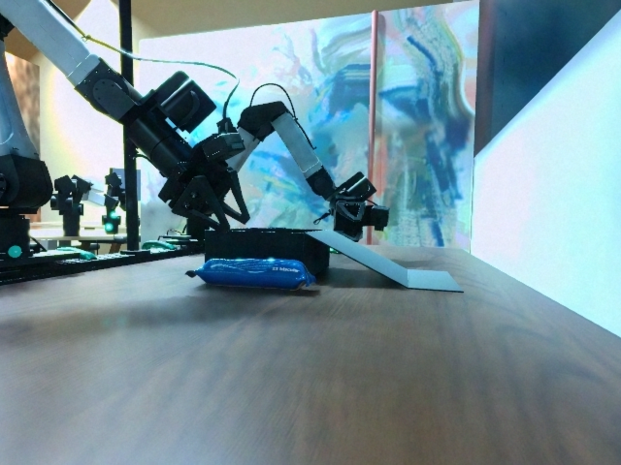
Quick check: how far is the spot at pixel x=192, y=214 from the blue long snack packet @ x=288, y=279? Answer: It's about 16.0 centimeters.
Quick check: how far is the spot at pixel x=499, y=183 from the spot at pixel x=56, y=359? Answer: It's about 114.9 centimeters.
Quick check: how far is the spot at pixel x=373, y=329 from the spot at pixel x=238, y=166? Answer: It's about 73.3 centimeters.
